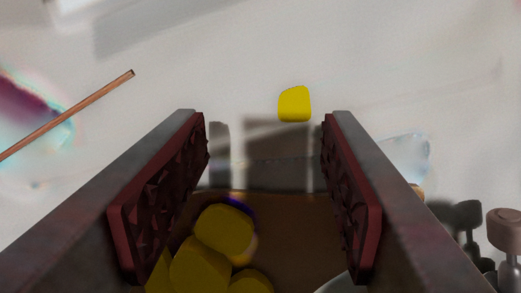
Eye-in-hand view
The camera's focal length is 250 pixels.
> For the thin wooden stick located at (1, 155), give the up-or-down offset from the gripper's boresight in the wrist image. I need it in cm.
down by 1.9
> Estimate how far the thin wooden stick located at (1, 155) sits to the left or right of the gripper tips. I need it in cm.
left by 10.9
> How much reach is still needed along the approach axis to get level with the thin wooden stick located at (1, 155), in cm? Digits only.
2.3
